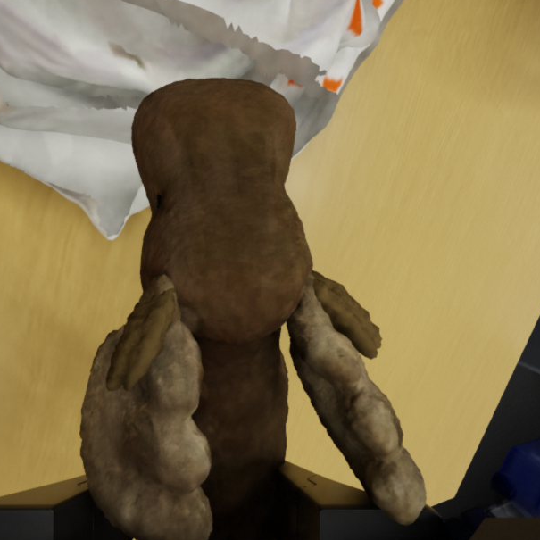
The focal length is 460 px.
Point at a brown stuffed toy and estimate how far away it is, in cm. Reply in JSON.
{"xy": [184, 430], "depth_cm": 10.5}
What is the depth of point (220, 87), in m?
0.130
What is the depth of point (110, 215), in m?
0.227
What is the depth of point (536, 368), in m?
0.618
